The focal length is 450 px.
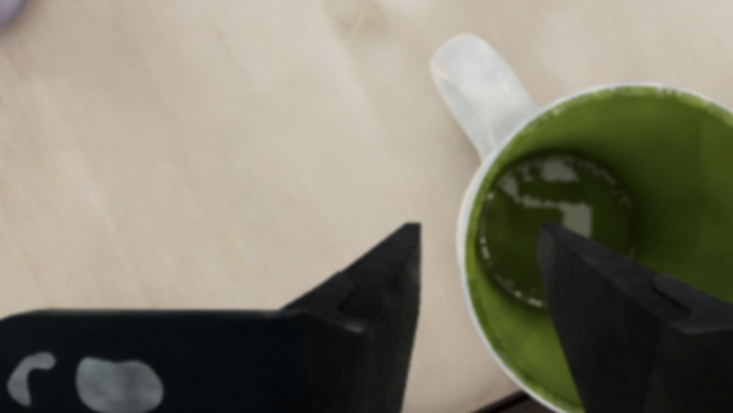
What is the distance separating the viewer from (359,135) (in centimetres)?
22.8

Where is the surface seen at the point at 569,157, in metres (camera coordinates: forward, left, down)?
(0.204, -0.099, -0.024)

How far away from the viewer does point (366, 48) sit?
226 millimetres

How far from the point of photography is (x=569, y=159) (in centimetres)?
20.4

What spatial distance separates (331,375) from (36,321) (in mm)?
25

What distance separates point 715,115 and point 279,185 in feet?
0.61

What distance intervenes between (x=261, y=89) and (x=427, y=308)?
0.14 meters

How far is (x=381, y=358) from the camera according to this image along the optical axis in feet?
0.22

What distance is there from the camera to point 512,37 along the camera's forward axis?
0.21 metres

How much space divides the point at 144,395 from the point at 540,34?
223 millimetres

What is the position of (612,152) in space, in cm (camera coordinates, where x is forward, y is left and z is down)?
(18.6, -11.0, -2.5)

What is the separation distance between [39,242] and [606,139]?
0.28m

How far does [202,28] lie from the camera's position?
0.24 meters

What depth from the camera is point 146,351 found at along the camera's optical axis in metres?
0.04

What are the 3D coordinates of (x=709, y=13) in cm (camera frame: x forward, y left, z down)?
(19.5, -16.7, -9.4)

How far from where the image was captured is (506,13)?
21.3 cm

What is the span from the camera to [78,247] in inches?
10.08
